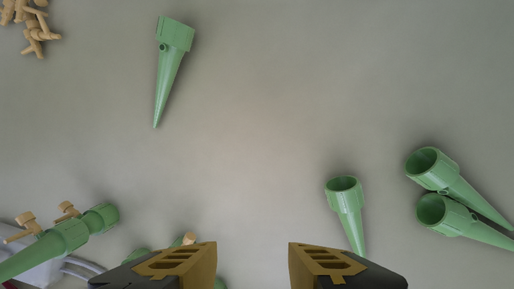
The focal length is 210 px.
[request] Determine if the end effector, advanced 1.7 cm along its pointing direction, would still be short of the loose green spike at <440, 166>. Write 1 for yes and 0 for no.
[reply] 1
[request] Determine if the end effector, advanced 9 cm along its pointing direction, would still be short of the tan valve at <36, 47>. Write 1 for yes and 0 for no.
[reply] 1
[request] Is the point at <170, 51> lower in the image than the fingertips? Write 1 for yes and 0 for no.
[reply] 0
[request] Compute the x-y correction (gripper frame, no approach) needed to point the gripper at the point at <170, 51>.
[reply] Left: 7.4 cm, up: 14.0 cm
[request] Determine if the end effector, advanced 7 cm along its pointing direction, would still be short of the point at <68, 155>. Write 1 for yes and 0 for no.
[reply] 1
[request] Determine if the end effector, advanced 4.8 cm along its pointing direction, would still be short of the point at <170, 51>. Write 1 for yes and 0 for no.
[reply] 1
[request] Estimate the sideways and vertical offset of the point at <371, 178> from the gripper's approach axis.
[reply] Right: 10.9 cm, up: 2.6 cm
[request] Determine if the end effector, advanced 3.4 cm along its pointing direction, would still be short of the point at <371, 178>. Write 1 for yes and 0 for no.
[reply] 1
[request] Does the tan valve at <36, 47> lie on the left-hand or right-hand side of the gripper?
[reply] Left
